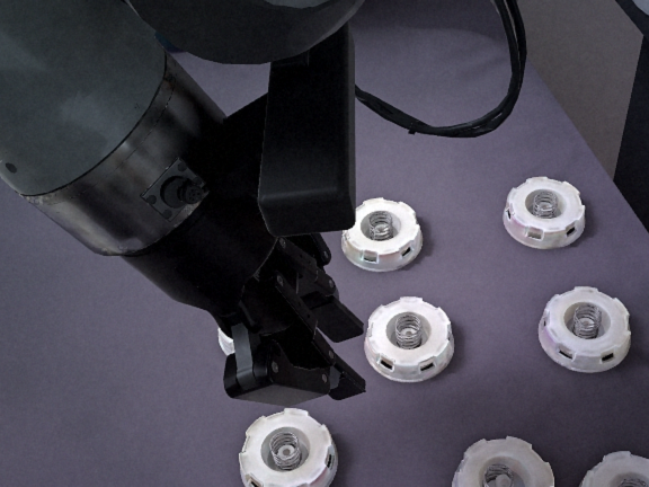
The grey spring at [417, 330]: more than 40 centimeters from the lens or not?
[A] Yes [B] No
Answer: A
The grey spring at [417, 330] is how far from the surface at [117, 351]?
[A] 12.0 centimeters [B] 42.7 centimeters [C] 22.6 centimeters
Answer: C
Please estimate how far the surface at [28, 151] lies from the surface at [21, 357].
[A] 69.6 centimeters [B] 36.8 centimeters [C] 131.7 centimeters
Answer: B
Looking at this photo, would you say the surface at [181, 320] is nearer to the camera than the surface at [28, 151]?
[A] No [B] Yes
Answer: A
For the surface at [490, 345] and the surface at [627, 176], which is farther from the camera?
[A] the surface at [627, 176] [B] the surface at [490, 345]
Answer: A
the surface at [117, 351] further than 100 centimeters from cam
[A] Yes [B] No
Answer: B
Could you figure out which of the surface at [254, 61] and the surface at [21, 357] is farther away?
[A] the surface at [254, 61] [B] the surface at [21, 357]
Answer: B
